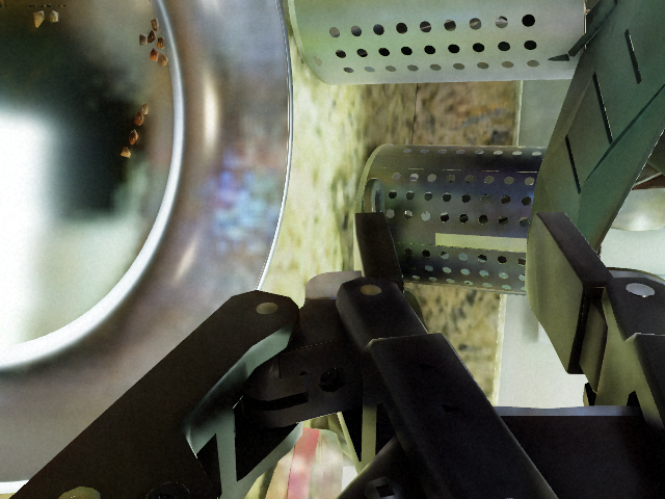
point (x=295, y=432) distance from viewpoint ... 12.6 cm.
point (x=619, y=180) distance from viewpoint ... 31.9 cm.
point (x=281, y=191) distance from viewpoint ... 36.4 cm.
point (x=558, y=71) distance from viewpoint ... 41.7 cm.
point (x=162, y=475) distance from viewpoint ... 8.3 cm.
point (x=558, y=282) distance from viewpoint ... 14.7 cm.
